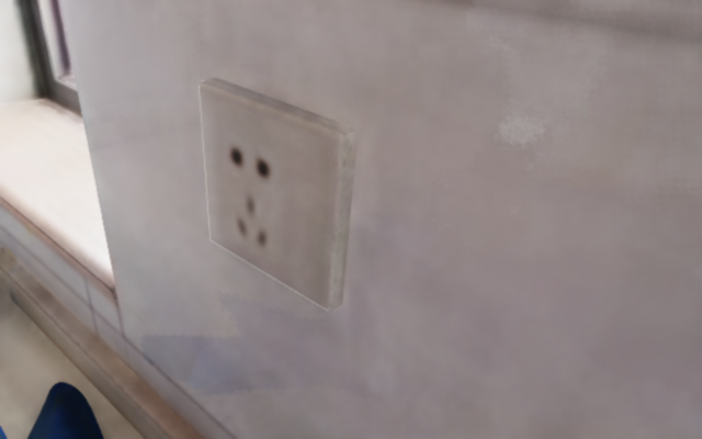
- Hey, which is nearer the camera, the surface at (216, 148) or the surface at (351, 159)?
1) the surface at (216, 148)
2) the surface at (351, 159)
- 2
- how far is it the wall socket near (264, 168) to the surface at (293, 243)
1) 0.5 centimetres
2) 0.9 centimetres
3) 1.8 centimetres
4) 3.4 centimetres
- 4
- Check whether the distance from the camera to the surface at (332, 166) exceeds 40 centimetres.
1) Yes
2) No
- 2
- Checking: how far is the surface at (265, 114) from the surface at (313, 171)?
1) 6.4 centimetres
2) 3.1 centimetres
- 2
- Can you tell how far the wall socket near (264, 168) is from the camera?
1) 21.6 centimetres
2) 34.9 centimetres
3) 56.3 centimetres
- 1
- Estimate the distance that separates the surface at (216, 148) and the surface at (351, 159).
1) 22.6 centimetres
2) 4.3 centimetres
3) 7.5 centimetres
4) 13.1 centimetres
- 3
